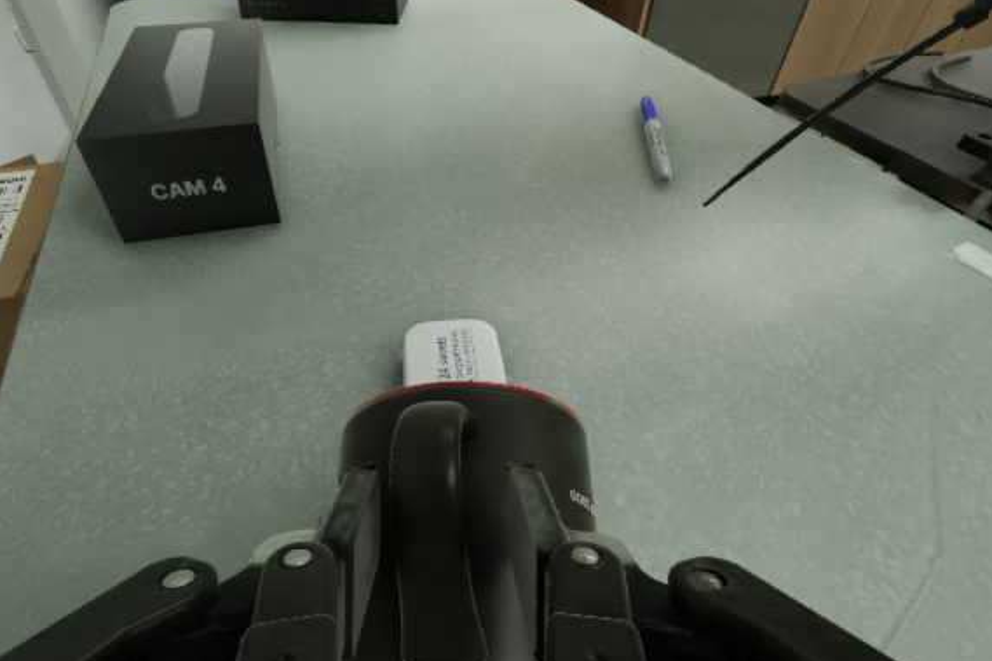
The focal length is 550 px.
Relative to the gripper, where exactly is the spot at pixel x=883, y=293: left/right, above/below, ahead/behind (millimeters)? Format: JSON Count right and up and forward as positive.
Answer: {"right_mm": 263, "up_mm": 38, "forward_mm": 194}
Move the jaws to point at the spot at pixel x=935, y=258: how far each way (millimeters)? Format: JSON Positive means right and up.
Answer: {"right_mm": 317, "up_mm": 58}
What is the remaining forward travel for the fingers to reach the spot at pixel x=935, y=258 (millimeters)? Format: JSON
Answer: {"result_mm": 220}
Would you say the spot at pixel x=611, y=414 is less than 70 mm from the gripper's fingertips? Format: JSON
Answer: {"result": false}
